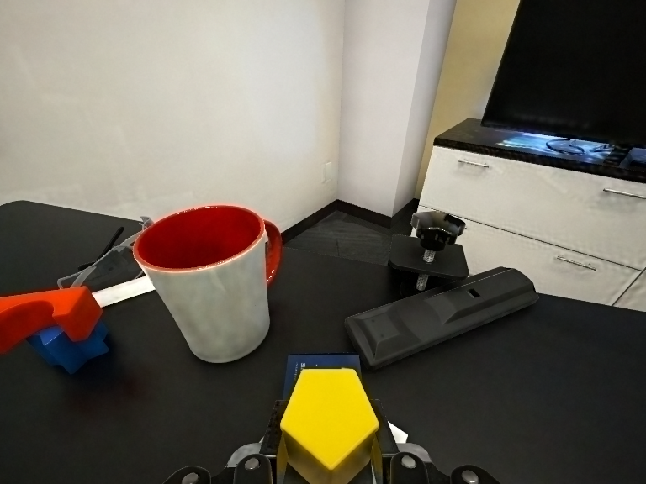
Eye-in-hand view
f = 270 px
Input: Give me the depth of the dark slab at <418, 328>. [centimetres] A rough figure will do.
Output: 24 centimetres
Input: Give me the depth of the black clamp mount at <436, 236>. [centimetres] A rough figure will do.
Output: 24 centimetres
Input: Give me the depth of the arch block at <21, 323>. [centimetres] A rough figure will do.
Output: 20 centimetres
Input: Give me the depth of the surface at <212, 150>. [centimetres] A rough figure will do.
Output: 118 centimetres
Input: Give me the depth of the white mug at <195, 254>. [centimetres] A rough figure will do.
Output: 24 centimetres
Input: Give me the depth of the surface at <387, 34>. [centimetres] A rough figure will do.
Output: 143 centimetres
